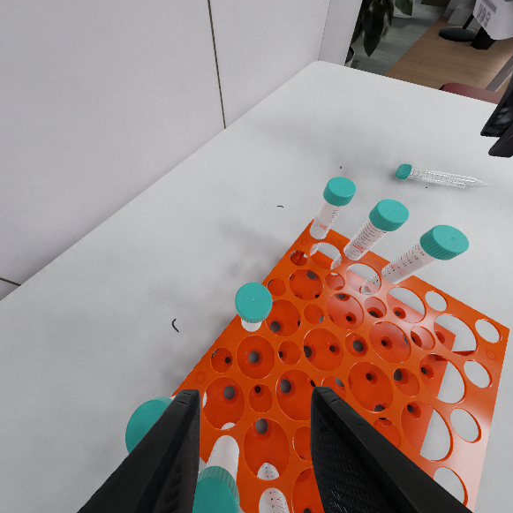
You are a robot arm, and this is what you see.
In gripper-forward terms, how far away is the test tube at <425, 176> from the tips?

24.3 centimetres

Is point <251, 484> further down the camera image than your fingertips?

Yes

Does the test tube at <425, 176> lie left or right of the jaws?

Right

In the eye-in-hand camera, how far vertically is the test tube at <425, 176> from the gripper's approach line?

14.4 centimetres up

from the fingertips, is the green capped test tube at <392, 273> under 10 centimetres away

No

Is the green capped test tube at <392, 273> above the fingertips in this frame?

Yes

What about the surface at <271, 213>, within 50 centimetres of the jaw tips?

Yes

